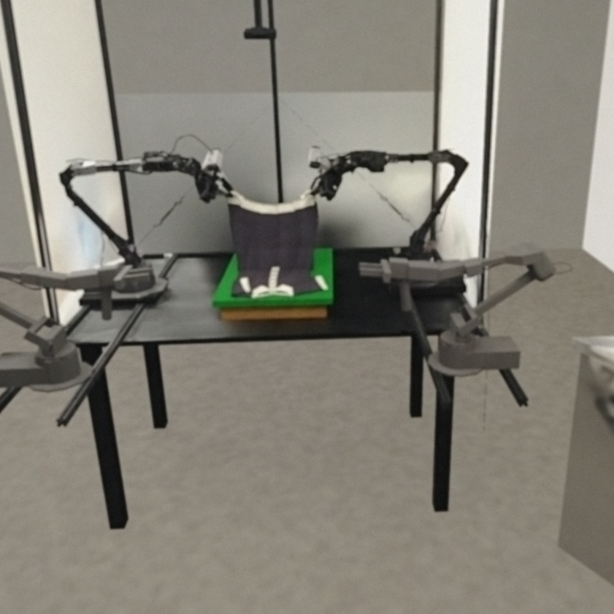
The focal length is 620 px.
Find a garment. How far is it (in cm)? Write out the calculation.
Location: (275, 233)
Opposite edges: (234, 245), (315, 242)
Apparent span = sqrt((315 - 234)^2 + (245 - 242)^2) = 81 px
Physical span ≈ 27.5 cm
Depth = focal length * physical span / apparent span = 620 * 27.5 / 81 = 210.5 cm
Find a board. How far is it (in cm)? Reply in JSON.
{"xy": [288, 303], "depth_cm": 188.5}
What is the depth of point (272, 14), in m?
2.23
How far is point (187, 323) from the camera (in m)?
1.89
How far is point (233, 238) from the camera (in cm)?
213.4
